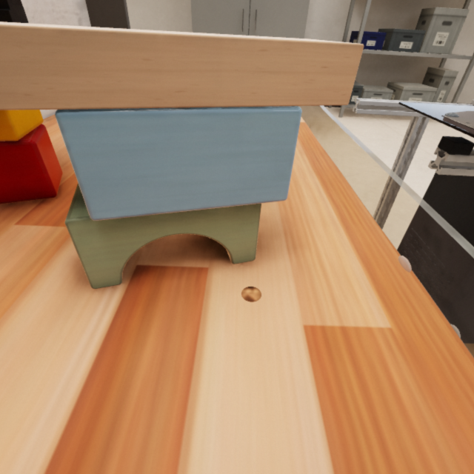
Let's figure out how wide the blue rectangular block at (210, 157) is. (in m)
Answer:
Around 0.03 meters across.
What's the end-to-end length of the blue rectangular block at (210, 157) (m)?
Answer:
close to 0.06 meters
What distance is there between the red block at (38, 161) and the natural wood rectangular block at (75, 76) (m)?
Answer:
Best guess: 0.10 meters.
How far does the red block at (38, 161) lie from the point of view of this shot (m)?
Answer:
Somewhere near 0.13 meters.
What's the range from the camera to the blue rectangular block at (210, 157) (m)?
Answer:
Its depth is about 0.08 meters.
